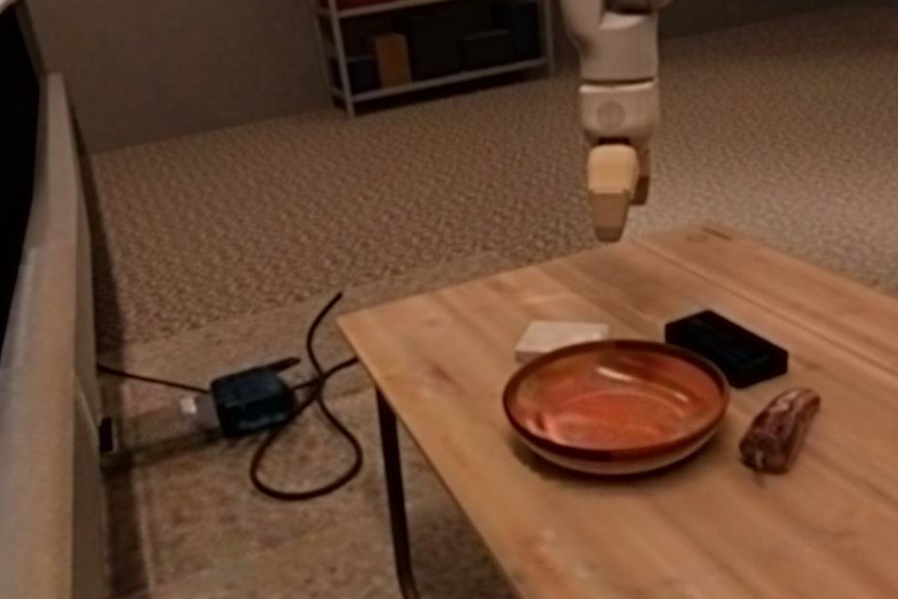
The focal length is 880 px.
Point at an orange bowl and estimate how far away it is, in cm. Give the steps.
Position in the image: (599, 414)
Edge pixels: (503, 406), (728, 406)
Span in pixels = 728 - 503 = 225 px
Real span ~ 20.4 cm
Depth = focal length * real span / span in pixels = 880 * 20.4 / 225 = 79.8 cm
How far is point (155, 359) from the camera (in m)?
2.205
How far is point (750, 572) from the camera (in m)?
0.653
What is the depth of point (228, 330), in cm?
231.7
